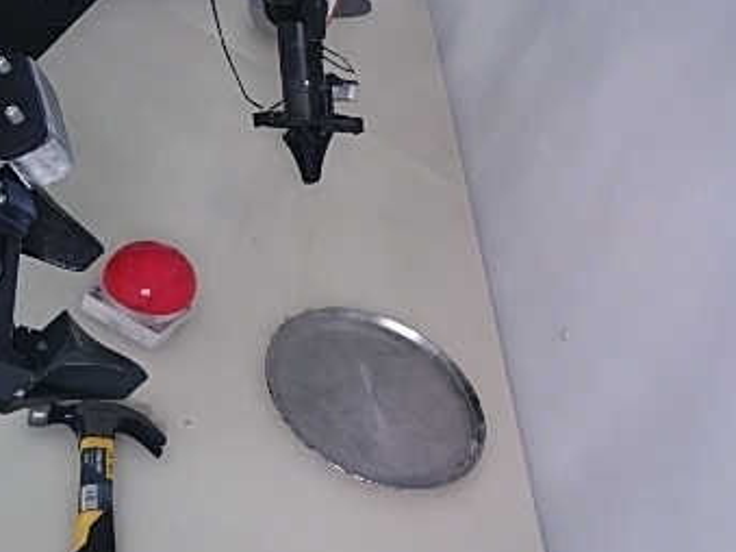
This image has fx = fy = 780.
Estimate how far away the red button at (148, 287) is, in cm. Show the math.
True span ≈ 9.6 cm
Edges: (119, 331), (175, 248)
Span in the image = √((175 − 119)² + (331 − 248)²) = 100 px
Depth = focal length × true span ÷ span in the image = 780 × 9.6 ÷ 100 = 74.9 cm
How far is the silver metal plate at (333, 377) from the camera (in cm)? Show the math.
True span ≈ 26.0 cm
Edges: (275, 332), (475, 466)
Span in the image = √((475 − 275)² + (466 − 332)²) = 241 px
Depth = focal length × true span ÷ span in the image = 780 × 26.0 ÷ 241 = 84.1 cm
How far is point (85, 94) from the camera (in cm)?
106.6
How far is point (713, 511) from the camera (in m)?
0.605
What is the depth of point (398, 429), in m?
0.836
